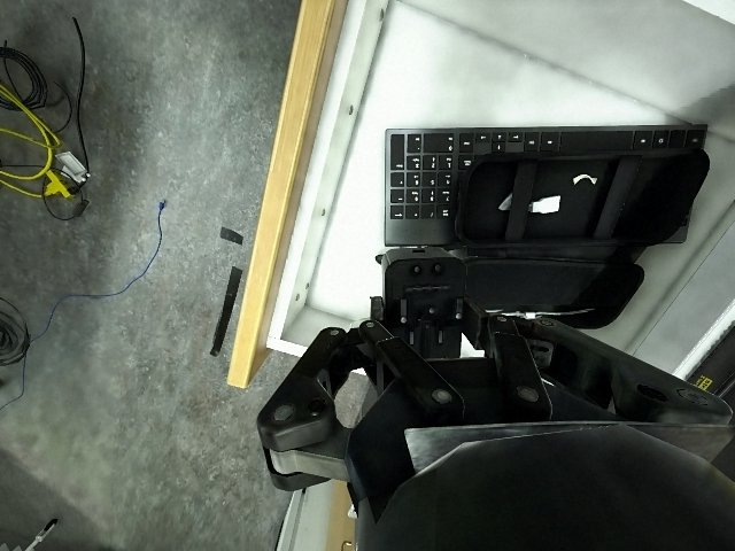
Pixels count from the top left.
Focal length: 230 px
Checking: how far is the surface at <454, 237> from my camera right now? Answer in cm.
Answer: Estimated at 28.1 centimetres.
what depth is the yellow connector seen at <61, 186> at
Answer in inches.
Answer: I'd estimate 37.1 inches.
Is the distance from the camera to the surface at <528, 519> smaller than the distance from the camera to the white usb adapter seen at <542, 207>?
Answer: Yes.
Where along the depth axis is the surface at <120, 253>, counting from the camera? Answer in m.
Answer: Roughly 1.039 metres.
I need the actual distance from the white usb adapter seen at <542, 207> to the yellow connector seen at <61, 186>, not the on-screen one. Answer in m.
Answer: It comes to 1.629 metres.
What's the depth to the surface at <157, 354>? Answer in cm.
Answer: Its depth is about 118.0 centimetres.
